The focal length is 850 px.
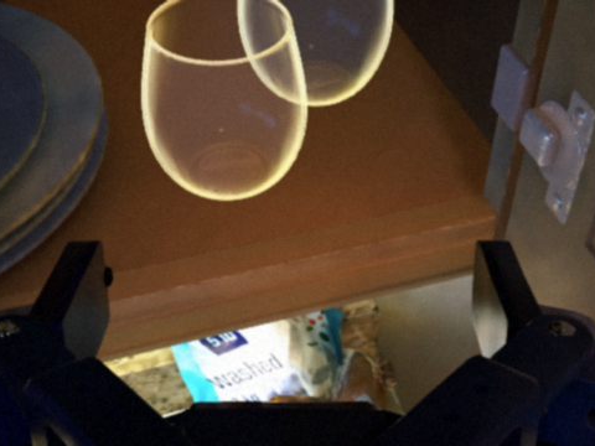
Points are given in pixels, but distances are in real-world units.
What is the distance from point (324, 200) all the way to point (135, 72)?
16.6 centimetres

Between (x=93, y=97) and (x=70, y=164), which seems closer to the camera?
(x=70, y=164)

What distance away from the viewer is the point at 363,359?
2.937 ft

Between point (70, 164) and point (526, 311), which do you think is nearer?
point (526, 311)

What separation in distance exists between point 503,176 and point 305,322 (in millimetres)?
489

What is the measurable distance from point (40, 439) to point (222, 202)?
1.011ft

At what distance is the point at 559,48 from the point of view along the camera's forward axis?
34.1 cm

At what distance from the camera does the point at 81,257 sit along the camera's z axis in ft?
0.61

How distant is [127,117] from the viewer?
1.626 ft

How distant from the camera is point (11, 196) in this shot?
39.5 centimetres

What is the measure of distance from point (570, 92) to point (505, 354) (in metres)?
0.22

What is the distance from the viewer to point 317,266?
1.365 feet

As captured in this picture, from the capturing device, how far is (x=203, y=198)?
1.453 feet

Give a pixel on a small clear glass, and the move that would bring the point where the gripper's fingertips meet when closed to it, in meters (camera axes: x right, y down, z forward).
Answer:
(221,83), offset (-0.032, -0.070, 0.168)

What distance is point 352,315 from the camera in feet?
3.02

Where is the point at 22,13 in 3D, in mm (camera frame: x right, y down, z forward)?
(-165, -126, 513)

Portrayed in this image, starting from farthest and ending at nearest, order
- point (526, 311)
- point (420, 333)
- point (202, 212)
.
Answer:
point (420, 333) > point (202, 212) > point (526, 311)

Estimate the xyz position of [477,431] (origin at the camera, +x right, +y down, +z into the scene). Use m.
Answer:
(0.026, 0.030, 0.121)
